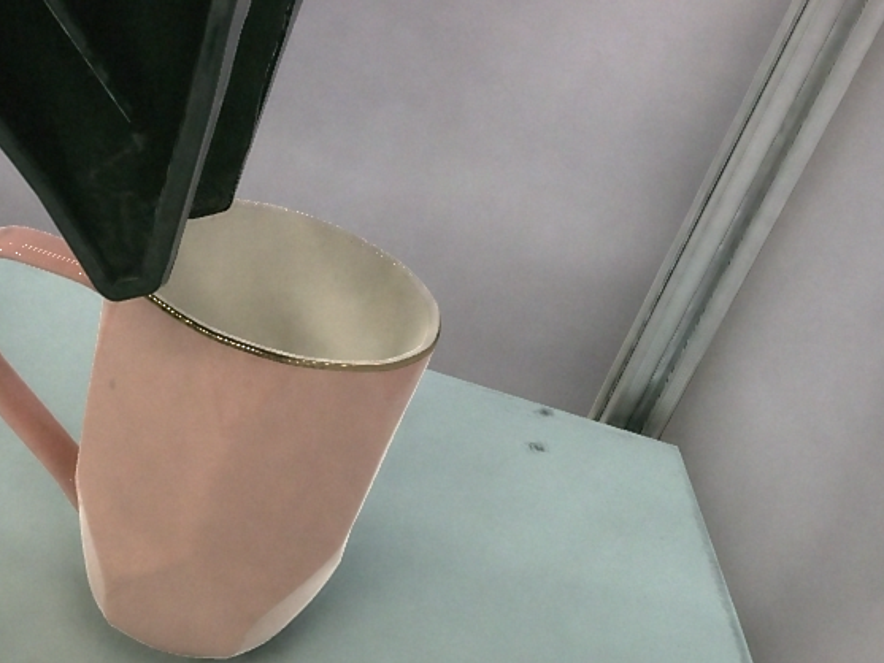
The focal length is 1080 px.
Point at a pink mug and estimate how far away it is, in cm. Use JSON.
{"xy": [262, 478], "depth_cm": 25.8}
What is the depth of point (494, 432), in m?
0.471
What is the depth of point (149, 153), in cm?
19.6
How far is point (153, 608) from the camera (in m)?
0.285
